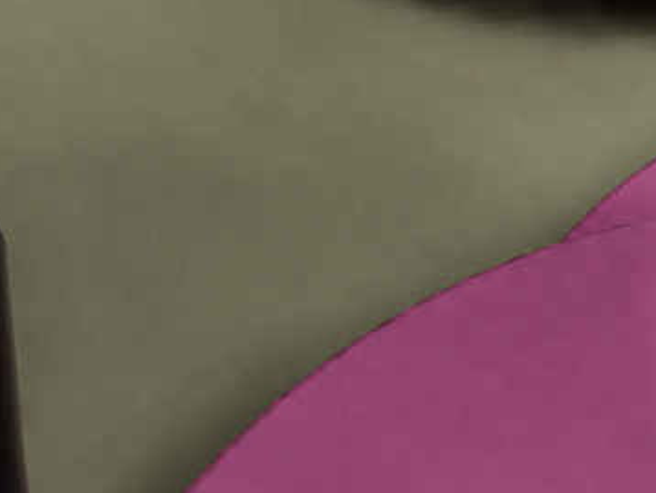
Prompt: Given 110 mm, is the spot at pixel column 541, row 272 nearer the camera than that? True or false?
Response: False

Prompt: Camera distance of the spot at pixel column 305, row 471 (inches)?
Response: 5.2 in

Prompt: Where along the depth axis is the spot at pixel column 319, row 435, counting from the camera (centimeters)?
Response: 13.3 cm

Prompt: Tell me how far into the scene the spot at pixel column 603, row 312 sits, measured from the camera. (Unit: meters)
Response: 0.144 m

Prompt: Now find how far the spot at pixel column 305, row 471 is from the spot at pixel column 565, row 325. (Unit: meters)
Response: 0.028 m

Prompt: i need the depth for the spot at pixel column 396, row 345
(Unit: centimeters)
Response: 13.8 cm

